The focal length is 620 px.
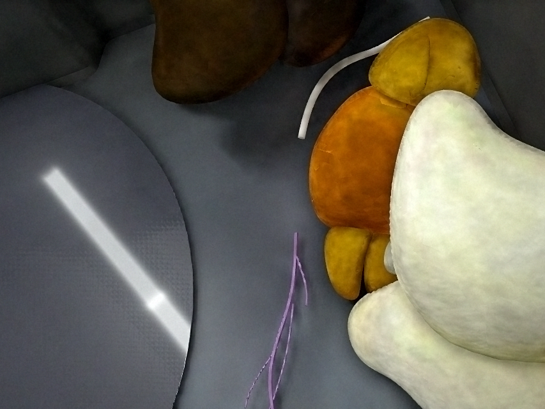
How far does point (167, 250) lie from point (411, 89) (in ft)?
0.25

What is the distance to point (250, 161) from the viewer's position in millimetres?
170

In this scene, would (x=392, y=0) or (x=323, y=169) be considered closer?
(x=323, y=169)

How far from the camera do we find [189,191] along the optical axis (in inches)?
6.72

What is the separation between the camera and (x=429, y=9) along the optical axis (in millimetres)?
177

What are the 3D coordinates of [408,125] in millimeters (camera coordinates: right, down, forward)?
(26, -15, 118)

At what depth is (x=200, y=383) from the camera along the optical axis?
15.1 cm

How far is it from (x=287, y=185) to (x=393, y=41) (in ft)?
0.16

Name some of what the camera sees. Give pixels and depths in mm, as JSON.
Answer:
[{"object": "yellow orange plush toy", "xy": [354, 215], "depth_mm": 139}]

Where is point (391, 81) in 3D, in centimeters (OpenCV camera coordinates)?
(2.4, -2.5, 12.5)

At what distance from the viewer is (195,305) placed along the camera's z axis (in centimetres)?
15.8

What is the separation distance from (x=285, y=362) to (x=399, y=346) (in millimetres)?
30

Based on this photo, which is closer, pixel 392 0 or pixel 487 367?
pixel 487 367

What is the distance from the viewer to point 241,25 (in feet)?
0.44

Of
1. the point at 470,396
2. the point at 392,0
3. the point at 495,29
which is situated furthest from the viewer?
the point at 392,0

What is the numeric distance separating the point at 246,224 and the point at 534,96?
0.248ft

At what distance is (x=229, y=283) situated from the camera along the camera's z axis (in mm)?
159

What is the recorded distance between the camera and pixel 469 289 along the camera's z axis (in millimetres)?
113
